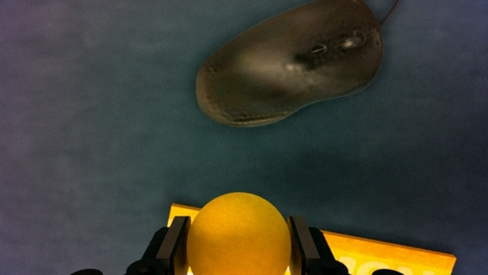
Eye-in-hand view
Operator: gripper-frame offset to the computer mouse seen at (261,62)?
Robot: 1.2 centimeters right, 7.8 centimeters up and 5.1 centimeters forward, gripper frame.
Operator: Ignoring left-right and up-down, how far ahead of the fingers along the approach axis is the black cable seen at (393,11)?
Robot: Approximately 8.1 centimeters.
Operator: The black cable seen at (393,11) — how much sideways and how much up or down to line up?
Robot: Slide 9.4 centimeters right and 10.8 centimeters up.
